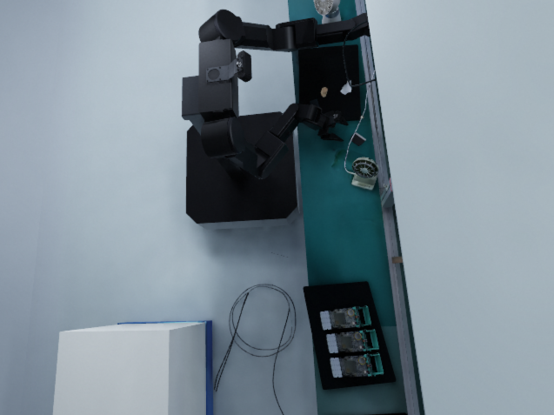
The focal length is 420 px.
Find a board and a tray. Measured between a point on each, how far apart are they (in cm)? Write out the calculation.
Board: pixel (341, 317), depth ≈ 154.2 cm
Tray: pixel (342, 298), depth ≈ 158.8 cm
Offset in the image plane ≈ 5.9 cm
Depth offset = 158.8 − 154.2 = 4.6 cm
Straight-line distance = √(offset in the image plane² + depth offset²) = √(5.9² + 4.6²) = 7.5 cm
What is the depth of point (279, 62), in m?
2.725
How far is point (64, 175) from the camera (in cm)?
283.2
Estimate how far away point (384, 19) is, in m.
1.303
